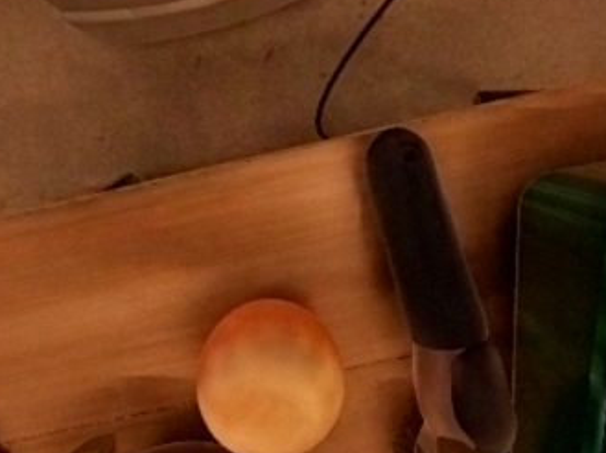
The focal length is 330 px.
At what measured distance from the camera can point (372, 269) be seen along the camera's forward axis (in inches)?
7.83

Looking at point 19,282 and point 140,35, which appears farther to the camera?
point 140,35

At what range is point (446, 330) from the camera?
0.527 feet

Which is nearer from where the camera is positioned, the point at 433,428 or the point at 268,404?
the point at 268,404

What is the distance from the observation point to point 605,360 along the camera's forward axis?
0.14m

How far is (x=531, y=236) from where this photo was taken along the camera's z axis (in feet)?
0.60

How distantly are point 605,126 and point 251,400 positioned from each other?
225 mm

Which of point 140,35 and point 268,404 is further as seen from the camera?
point 140,35

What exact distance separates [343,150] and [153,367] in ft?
0.57

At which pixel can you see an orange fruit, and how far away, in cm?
(266,404), 14.8 cm

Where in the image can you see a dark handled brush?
(441, 347)

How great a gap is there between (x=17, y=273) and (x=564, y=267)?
0.28 meters

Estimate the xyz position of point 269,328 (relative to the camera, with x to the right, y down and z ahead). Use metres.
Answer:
(-0.016, 0.046, 0.153)

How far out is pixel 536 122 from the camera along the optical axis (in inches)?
7.16

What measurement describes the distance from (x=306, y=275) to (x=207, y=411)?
8.4 cm

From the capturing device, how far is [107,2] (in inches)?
14.12

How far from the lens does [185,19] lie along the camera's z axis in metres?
0.43

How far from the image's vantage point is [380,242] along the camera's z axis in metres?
0.19

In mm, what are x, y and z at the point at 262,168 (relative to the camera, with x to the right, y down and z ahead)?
(-22, -31, 170)
